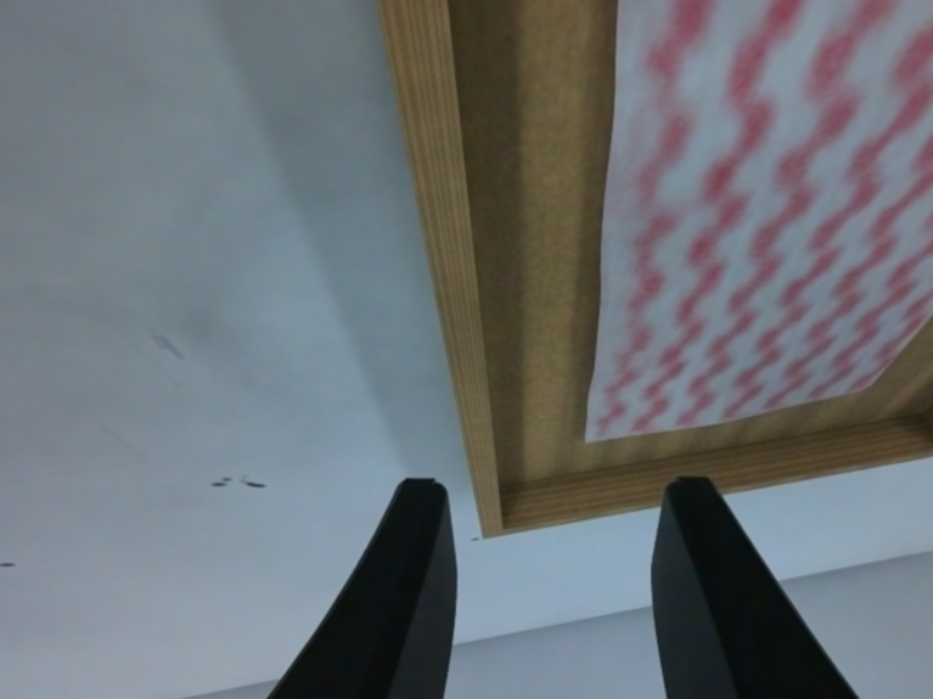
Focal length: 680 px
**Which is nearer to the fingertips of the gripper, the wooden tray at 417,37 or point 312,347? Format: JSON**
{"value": "wooden tray at 417,37"}

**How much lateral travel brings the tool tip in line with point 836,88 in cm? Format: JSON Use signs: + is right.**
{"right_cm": 4.9}

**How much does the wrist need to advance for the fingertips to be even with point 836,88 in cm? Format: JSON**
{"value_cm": 5.5}

